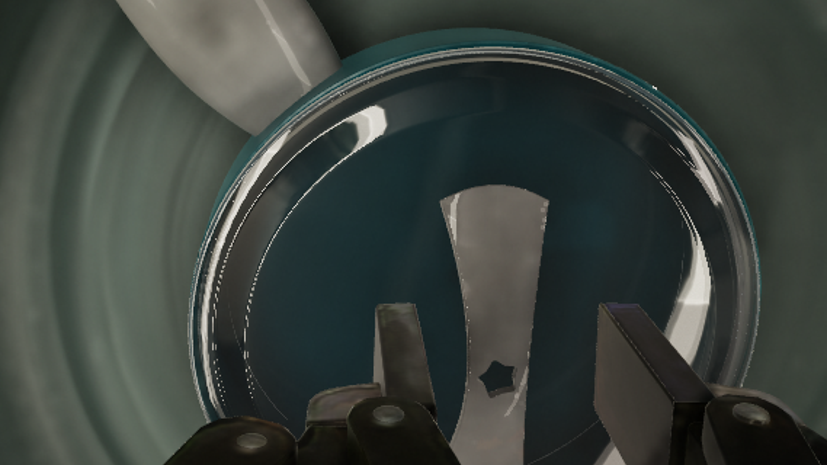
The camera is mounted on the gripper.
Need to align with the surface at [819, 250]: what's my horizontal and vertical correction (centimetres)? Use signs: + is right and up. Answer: 8, 0
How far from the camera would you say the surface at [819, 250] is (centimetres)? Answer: 21
